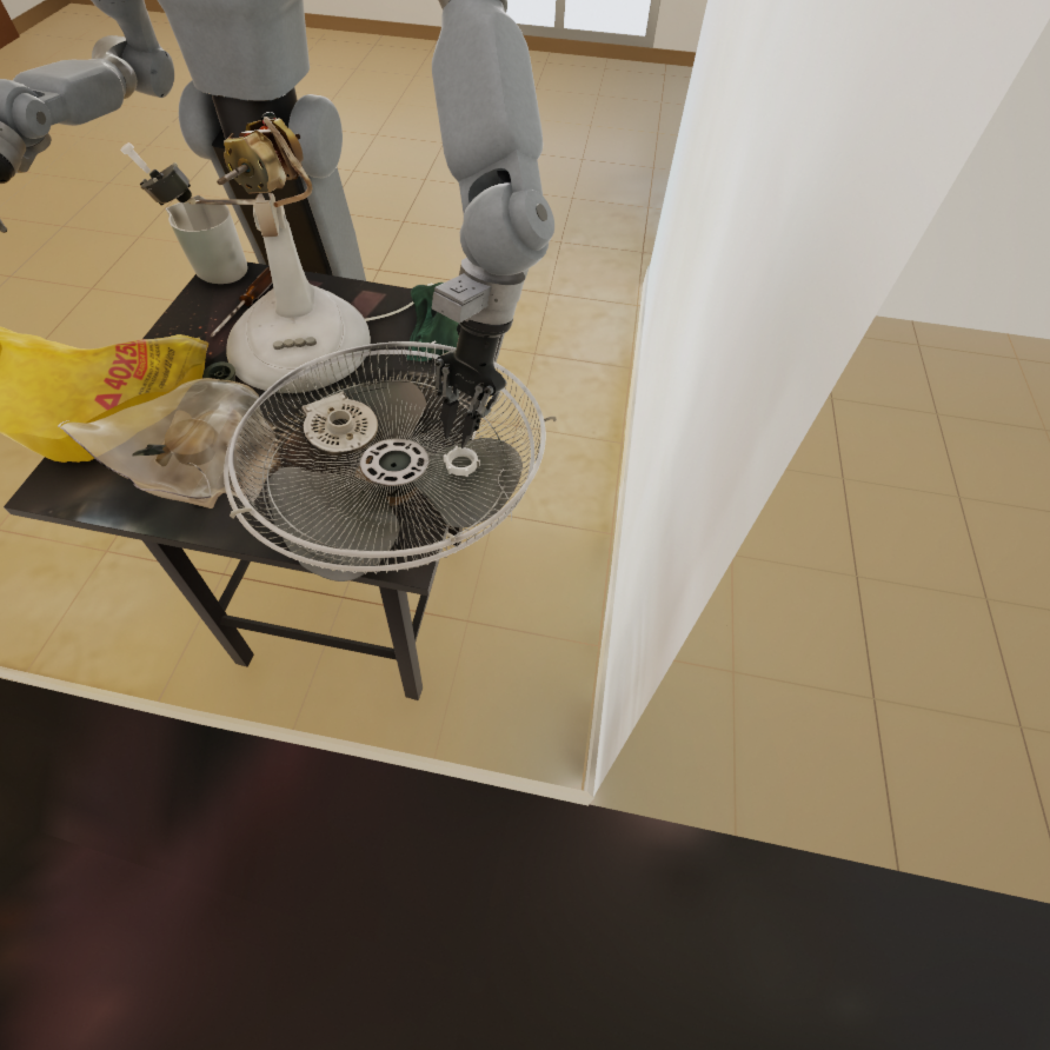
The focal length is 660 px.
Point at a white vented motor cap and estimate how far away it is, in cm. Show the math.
Pixel: (334, 405)
Endpoints: (305, 438), (374, 412)
Size in the image = √((374 − 305)² + (438 − 412)²) = 74 px
True size ≈ 10.6 cm
Distance from the camera = focal length × true size / size in the image = 660 × 10.6 / 74 = 94.5 cm
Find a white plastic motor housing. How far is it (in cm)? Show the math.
Pixel: (225, 253)
Endpoints: (183, 250), (236, 231)
Size in the image = √((236 − 183)² + (250 − 231)²) = 56 px
True size ≈ 9.5 cm
Distance from the camera = focal length × true size / size in the image = 660 × 9.5 / 56 = 112.0 cm
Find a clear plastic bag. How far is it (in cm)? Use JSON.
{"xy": [183, 427], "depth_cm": 91.6}
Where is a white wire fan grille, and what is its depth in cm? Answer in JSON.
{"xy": [540, 446], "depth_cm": 86.4}
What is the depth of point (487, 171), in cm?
71.2
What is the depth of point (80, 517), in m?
0.894
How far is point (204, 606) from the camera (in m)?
1.271
